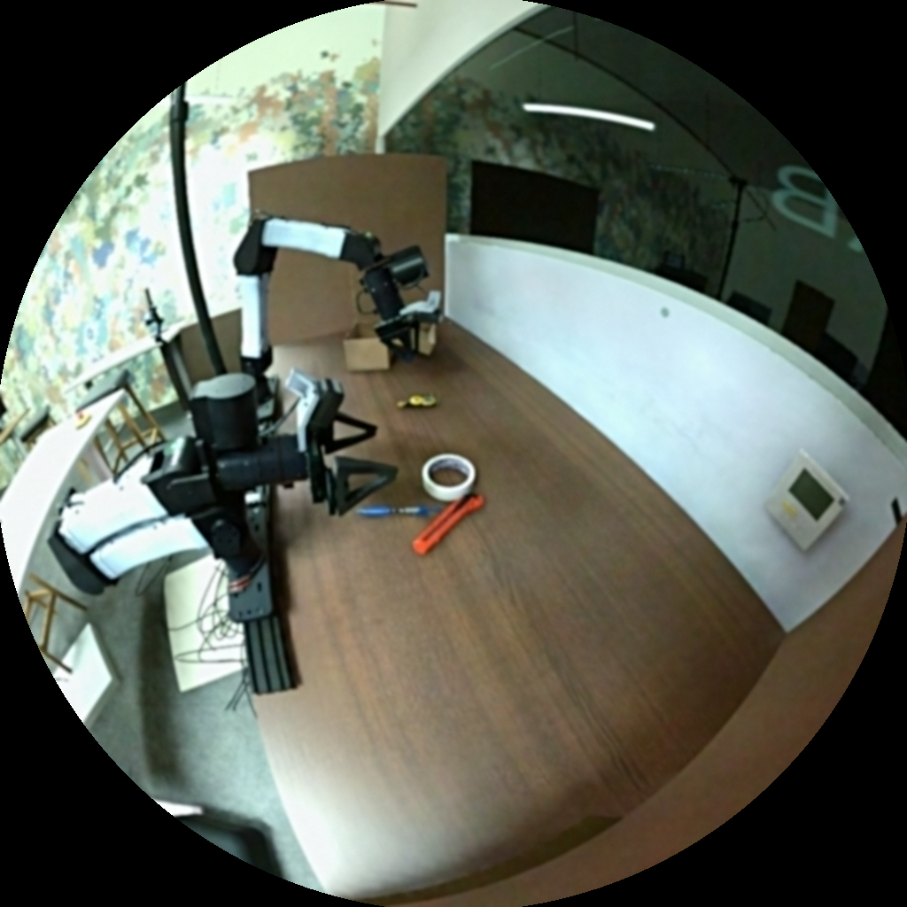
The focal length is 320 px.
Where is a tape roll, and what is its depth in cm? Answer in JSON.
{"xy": [458, 463], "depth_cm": 59.6}
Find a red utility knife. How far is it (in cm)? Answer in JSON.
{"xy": [439, 527], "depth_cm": 49.2}
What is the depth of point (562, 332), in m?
0.742
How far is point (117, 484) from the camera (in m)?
0.210
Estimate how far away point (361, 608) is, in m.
0.387
